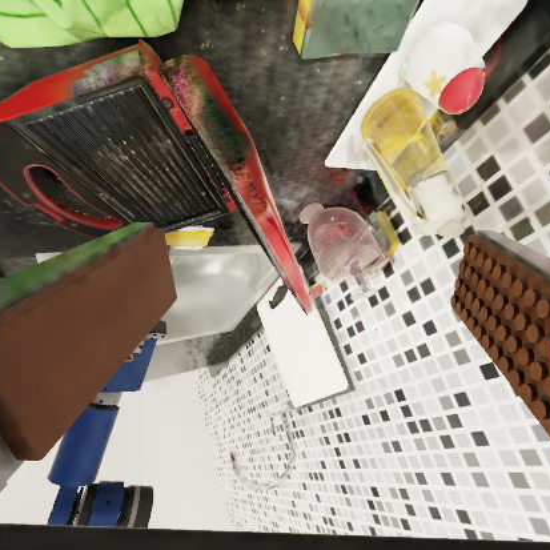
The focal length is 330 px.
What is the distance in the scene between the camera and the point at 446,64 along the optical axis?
36.8cm

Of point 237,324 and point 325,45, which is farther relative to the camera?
point 237,324

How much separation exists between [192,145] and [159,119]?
0.04 metres

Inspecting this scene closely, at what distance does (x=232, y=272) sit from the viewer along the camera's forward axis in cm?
102.9

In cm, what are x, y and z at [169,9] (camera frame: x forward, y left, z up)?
(30.0, 7.7, 19.9)

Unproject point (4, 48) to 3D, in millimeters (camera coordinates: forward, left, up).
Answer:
(311, 206, 169)

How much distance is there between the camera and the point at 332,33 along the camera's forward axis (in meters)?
0.34

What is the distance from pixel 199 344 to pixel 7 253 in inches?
30.46

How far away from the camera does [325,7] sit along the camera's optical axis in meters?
0.32

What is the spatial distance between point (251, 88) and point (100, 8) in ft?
0.51

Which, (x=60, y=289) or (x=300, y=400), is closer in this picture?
(x=60, y=289)

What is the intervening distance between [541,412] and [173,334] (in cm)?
110.7

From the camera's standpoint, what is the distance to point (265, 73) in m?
0.39

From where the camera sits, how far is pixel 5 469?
0.150 feet

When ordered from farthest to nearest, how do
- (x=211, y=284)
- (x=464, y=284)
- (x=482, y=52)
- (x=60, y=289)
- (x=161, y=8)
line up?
(x=211, y=284), (x=482, y=52), (x=161, y=8), (x=464, y=284), (x=60, y=289)

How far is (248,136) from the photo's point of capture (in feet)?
0.87

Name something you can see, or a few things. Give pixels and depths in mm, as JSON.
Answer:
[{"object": "sandwich press", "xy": [152, 131], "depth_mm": 357}, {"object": "white rectangular tray", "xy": [481, 0], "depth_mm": 371}, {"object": "beige cutting board", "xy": [306, 352], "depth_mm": 820}]

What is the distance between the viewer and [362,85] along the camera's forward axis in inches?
16.96
